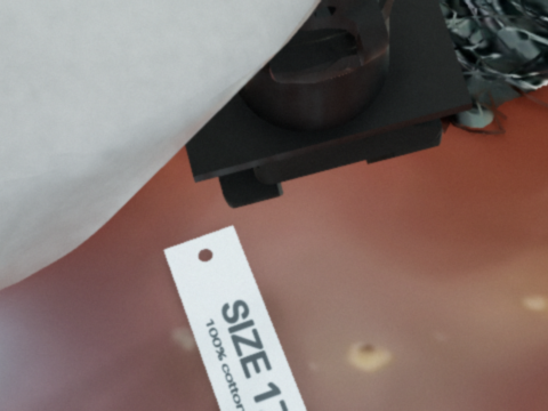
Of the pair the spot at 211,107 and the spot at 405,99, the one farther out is the spot at 405,99.
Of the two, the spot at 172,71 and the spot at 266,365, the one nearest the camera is the spot at 172,71.
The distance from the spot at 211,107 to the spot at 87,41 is 0.032 metres.
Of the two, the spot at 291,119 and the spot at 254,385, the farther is the spot at 254,385.
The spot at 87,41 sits 0.288 metres from the camera.
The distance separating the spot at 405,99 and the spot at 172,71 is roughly 0.230 metres.
